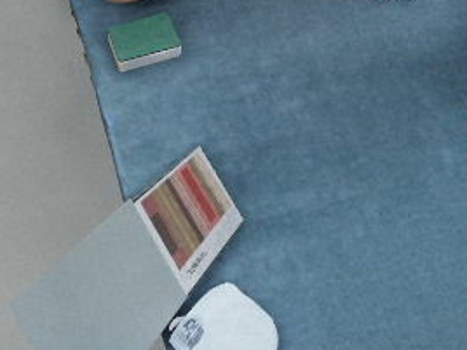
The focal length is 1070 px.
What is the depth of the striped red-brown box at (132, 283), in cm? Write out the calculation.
True size ≈ 17.8 cm
Edges: (88, 233), (168, 323)
Size in pixels = √((168 − 88)² + (323 − 233)²) = 120 px
Distance = focal length × true size / size in pixels = 1070 × 17.8 / 120 = 158.7 cm
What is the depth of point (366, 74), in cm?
172.1
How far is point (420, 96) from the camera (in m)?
1.71
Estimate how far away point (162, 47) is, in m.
1.70
